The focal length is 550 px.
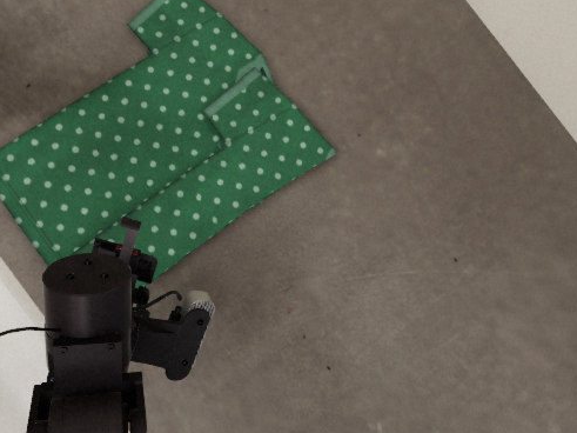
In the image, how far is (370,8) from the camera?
831 mm

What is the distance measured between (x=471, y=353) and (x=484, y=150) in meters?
0.295

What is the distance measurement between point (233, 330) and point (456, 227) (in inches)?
13.96

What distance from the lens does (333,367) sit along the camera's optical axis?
2.424ft

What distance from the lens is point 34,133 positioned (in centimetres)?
66.1

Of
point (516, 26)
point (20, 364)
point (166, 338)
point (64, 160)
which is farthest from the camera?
point (516, 26)

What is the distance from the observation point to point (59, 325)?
361mm

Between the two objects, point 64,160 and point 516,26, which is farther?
point 516,26

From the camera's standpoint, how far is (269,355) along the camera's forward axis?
2.350 feet

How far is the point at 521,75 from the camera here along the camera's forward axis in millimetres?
890

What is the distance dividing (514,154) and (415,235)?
210mm

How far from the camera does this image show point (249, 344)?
27.98 inches

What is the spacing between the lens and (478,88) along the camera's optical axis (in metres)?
0.865

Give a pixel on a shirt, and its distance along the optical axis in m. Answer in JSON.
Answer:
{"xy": [203, 87], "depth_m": 0.734}

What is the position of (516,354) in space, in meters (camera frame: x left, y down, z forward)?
(-0.316, 0.193, 0.819)

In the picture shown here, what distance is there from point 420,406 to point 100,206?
0.498m

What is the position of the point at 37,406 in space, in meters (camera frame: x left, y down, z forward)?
(0.166, 0.126, 0.351)

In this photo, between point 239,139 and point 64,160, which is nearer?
point 64,160
